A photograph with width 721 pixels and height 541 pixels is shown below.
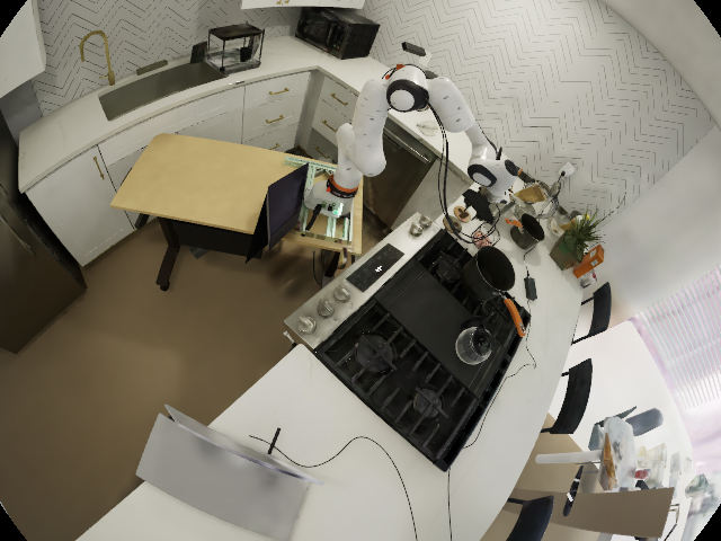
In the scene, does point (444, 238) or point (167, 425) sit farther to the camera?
point (444, 238)

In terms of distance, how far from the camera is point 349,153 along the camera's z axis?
1020mm

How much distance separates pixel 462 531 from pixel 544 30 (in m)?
2.494

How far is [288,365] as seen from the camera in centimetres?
78.9

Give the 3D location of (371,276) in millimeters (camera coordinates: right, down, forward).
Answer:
(37, 21, 1014)

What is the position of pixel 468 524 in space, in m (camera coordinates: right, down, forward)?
(0.354, 0.836, 0.673)

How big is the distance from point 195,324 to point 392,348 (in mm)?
1274

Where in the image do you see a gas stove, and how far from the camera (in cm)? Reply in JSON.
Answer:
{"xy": [347, 379], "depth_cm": 80.5}

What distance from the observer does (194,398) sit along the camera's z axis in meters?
1.373

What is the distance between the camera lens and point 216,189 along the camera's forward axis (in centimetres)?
119.6

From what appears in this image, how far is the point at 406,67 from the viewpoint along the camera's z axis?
749 mm

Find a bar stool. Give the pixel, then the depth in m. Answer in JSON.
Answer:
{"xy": [537, 521], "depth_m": 0.659}

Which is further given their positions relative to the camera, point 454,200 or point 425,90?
point 454,200

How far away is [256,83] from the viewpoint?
4.886 ft

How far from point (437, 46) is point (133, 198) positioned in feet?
7.014

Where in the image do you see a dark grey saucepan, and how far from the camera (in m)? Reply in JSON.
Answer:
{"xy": [490, 273], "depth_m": 1.132}

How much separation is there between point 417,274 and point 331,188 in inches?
19.58

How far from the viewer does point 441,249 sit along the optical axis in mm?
1210

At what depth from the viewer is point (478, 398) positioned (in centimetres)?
87.6

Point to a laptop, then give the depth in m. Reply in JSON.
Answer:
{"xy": [260, 488], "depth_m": 0.587}

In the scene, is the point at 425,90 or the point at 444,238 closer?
the point at 425,90

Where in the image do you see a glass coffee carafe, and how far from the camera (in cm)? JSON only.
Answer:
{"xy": [462, 352], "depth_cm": 89.9}
